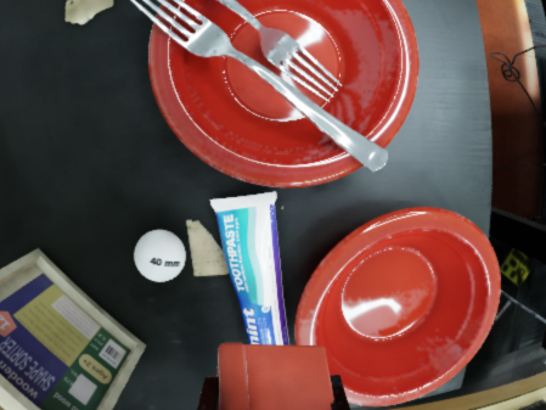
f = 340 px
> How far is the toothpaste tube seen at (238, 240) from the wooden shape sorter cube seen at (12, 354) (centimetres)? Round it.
roughly 19 centimetres
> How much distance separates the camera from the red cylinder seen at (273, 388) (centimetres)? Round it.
roughly 11 centimetres
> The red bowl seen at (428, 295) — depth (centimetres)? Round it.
roughly 28 centimetres
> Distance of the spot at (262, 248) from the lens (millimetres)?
roughly 246 millimetres
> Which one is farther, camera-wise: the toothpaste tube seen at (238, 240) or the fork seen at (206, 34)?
the toothpaste tube
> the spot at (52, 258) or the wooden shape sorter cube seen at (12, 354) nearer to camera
the wooden shape sorter cube seen at (12, 354)
